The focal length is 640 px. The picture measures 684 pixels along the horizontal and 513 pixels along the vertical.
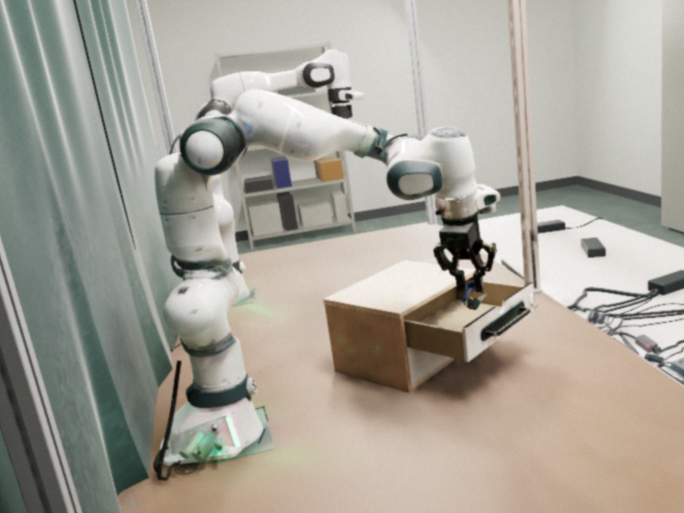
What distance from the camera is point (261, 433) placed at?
147.4cm

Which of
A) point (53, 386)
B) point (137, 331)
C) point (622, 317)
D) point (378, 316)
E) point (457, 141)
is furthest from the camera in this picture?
point (622, 317)

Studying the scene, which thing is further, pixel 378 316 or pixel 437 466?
pixel 378 316

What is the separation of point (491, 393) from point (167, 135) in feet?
6.36

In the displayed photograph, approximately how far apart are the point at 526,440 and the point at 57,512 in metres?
0.88

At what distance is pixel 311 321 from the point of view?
82.98 inches

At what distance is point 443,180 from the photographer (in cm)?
126.5

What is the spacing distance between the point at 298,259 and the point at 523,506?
1.87 metres

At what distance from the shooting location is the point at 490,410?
4.645 ft

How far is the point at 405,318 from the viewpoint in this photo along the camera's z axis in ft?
5.29

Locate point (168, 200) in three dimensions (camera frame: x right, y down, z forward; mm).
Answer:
(-335, -109, 1287)

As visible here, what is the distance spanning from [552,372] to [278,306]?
106.2 centimetres

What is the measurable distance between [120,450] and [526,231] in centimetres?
132.5

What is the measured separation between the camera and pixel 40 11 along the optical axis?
4.478 feet

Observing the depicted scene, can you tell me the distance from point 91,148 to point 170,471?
2.525ft

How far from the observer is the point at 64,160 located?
1310 millimetres

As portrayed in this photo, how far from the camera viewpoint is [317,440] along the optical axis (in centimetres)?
141.3

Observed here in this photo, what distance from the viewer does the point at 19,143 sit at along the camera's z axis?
1.08 metres

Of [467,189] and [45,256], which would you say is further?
[467,189]

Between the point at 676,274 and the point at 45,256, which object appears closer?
the point at 45,256

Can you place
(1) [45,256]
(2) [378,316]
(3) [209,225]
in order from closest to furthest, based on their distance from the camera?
(1) [45,256] → (3) [209,225] → (2) [378,316]

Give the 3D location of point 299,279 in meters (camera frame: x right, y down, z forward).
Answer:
(-0.164, 0.092, 2.563)

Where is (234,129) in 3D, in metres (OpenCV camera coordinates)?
(-0.199, -0.238, 1.224)
